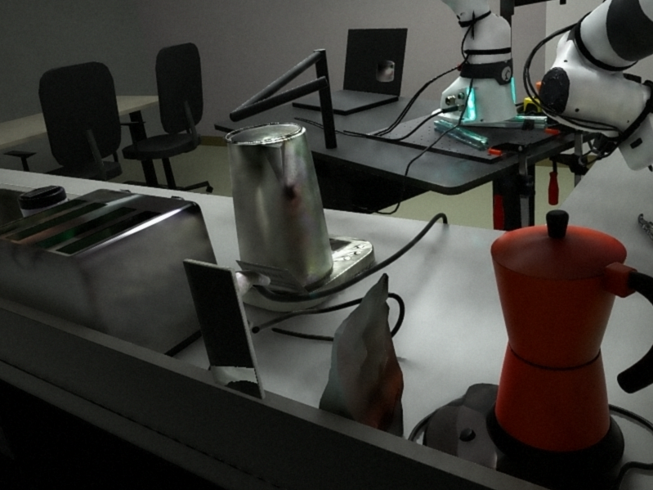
the bag @ x=364, y=378 camera distance ... 533 millimetres
closer to camera (the black power cable @ x=392, y=258 vs the red moka pot @ x=553, y=406) ... the red moka pot
farther from viewpoint the surface at x=30, y=344 vs the surface at x=477, y=32 ... the surface at x=477, y=32
the steel kettle @ x=285, y=208 z-depth ... 843 millimetres
camera depth of the surface at x=12, y=246 ... 761 millimetres
3D dist the red moka pot @ x=553, y=406 to the bag @ x=364, y=378 ... 160 millimetres
